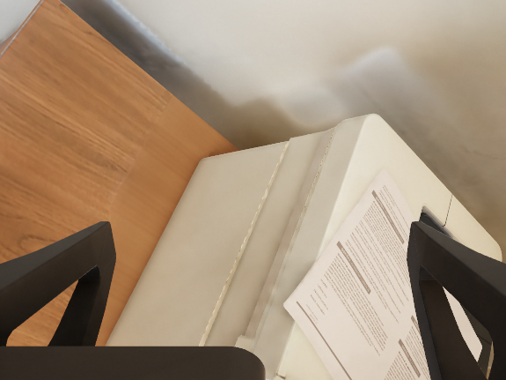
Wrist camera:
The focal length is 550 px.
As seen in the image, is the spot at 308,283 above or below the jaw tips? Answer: In the image, the spot at 308,283 is below the jaw tips.
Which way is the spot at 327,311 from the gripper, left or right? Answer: It's right for the spot at 327,311.
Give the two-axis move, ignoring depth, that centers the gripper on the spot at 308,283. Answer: Approximately 31 mm right and 235 mm down.
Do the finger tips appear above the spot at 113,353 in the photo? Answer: Yes.
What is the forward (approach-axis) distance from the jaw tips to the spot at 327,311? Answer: About 251 mm, forward only.
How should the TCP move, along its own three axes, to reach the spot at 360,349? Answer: Move 84 mm right, 318 mm down and 253 mm forward.
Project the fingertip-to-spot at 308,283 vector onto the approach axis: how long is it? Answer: Approximately 253 mm.
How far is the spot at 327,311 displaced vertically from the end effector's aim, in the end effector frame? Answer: Looks like 267 mm down.
